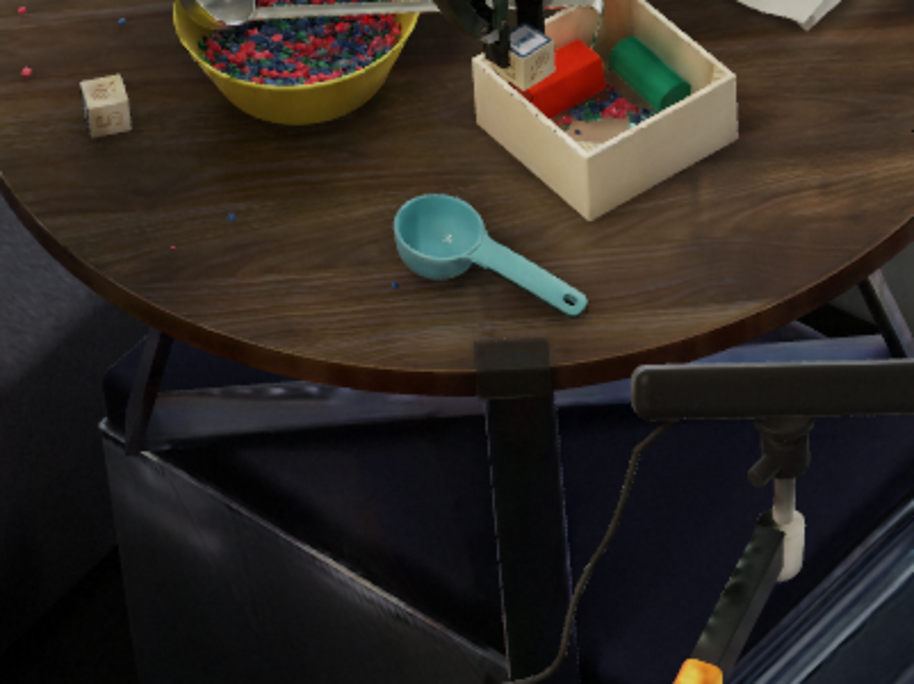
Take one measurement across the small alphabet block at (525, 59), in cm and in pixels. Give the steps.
Physical size ≈ 3.9 cm
Opposite edges: (511, 81), (543, 34)
Size in pixels = √((543 - 511)² + (81 - 34)²) = 57 px
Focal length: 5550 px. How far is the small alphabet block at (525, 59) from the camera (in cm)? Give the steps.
Distance = focal length × physical size / size in pixels = 5550 × 3.9 / 57 = 379.7 cm
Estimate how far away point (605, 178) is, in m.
3.83
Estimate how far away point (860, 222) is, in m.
3.82
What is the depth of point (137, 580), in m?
4.52
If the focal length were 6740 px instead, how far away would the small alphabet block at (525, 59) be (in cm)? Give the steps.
Distance = focal length × physical size / size in pixels = 6740 × 3.9 / 57 = 461.2 cm
